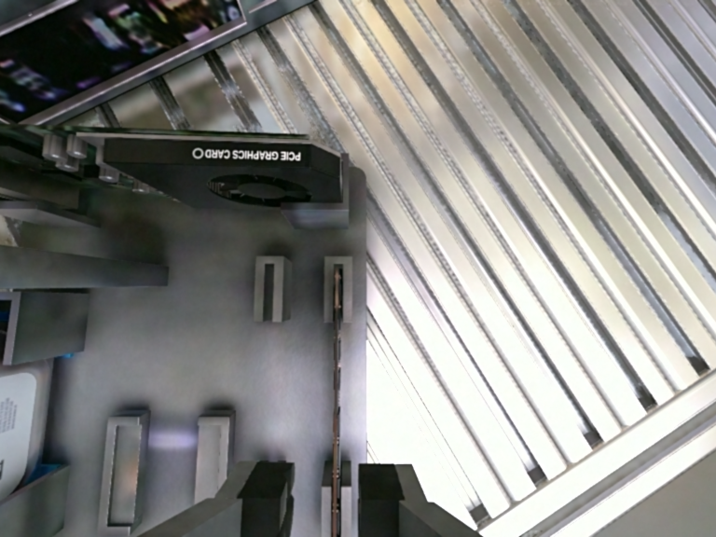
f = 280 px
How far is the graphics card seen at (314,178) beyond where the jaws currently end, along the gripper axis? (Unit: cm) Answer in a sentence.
The approach depth from the fingertips to the graphics card is about 1.8cm.
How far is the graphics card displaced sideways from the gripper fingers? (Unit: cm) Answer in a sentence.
Laterally, the graphics card lies away from the gripper tips by 0.7cm left.
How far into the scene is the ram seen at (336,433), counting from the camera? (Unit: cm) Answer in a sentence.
The z-distance from the camera to the ram seen at (336,433) is 13.1cm.
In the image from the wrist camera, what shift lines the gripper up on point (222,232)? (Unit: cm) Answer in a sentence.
Lining up the fingers on point (222,232) means moving them 7.0cm left and 9.2cm up.
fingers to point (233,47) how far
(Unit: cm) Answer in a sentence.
The Euclidean distance from the gripper fingertips to point (233,47) is 25.4cm.
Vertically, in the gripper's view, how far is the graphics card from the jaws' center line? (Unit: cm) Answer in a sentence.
In the gripper's frame, the graphics card sits relative to its pointing line, up or down, at 9.7cm up.
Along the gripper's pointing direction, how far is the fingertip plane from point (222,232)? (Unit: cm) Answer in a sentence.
The forward distance from the fingertips along the gripper's axis to point (222,232) is 8.4cm.
